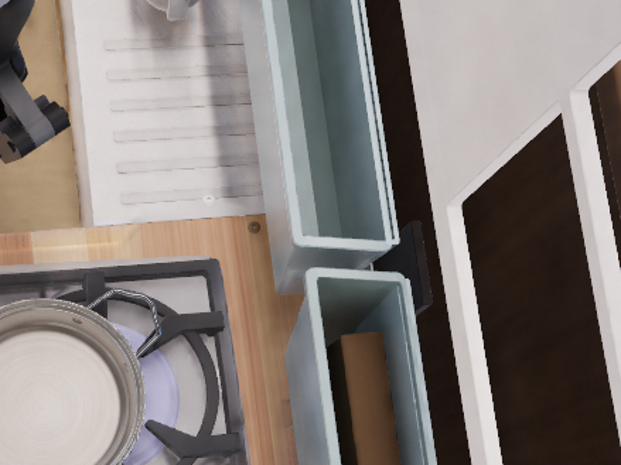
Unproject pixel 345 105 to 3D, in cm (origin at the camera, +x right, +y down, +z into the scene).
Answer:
(1.6, -5.9, 61.2)

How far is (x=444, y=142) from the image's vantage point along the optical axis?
0.498 m

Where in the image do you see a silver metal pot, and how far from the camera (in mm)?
(30, 385), 647 mm

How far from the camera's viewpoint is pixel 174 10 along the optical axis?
0.701 m

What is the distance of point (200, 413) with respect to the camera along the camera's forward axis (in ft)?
2.236

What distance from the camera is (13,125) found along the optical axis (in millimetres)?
528

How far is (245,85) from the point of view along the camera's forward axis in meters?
0.751

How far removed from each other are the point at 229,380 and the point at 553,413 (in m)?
0.206

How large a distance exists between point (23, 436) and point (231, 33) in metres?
0.265

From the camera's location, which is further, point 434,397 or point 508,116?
point 434,397

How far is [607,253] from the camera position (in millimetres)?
380

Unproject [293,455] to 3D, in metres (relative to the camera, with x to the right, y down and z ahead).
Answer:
(-0.009, 0.121, 0.698)

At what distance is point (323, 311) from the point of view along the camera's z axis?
0.596 meters

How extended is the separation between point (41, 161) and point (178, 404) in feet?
0.693

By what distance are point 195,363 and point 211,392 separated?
0.91 inches

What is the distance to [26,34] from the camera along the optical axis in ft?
2.730
